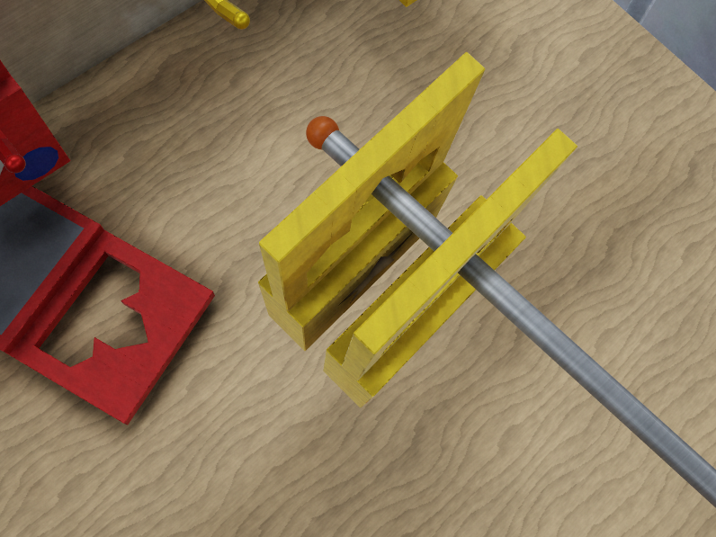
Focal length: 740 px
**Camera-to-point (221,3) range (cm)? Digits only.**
23.1

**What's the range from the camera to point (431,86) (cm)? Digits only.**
16.3

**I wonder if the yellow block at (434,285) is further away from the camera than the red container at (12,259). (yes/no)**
no

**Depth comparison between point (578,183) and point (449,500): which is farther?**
point (578,183)

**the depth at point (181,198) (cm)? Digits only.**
34.7

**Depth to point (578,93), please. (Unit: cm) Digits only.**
37.6

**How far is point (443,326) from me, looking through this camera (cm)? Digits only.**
33.1

